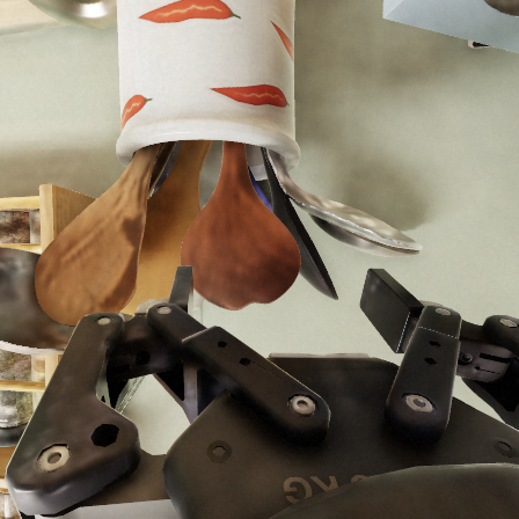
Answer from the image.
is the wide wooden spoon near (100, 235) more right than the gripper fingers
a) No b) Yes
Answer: a) No
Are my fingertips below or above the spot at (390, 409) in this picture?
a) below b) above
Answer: b) above
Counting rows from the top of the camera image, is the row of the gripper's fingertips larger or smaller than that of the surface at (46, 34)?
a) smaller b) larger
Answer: b) larger
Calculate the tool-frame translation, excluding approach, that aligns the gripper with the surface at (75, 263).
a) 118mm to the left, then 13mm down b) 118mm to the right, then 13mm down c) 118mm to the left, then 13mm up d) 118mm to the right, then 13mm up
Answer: a) 118mm to the left, then 13mm down
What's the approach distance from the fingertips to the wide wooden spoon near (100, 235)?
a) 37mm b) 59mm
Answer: b) 59mm
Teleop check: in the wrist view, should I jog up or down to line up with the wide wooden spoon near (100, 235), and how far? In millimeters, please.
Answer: 2mm up
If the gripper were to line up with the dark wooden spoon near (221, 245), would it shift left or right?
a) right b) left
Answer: b) left
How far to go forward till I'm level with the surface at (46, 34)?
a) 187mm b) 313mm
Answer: b) 313mm
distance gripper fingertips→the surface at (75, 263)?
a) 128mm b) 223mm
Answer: a) 128mm
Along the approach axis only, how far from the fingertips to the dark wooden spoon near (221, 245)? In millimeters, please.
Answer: 20mm
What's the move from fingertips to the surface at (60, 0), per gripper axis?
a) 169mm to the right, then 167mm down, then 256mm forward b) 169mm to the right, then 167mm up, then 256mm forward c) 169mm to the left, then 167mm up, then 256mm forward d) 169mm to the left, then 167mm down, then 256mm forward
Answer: c) 169mm to the left, then 167mm up, then 256mm forward
